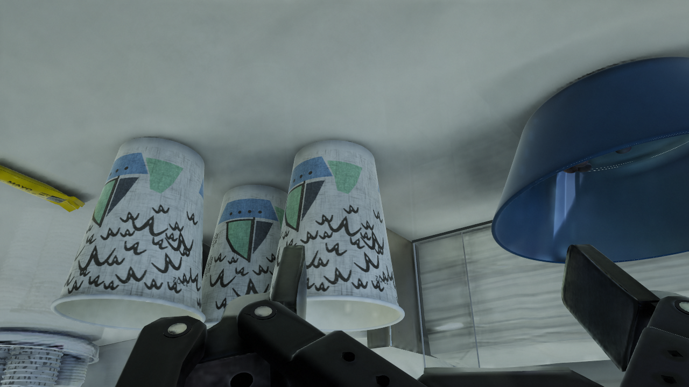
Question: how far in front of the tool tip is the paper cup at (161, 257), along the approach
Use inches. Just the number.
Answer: 4.0

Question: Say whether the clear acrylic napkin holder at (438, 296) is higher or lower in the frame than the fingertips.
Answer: lower

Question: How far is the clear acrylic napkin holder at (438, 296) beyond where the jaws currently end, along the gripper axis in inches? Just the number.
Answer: 9.5

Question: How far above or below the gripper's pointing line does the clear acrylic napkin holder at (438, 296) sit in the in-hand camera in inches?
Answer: 6.4 down

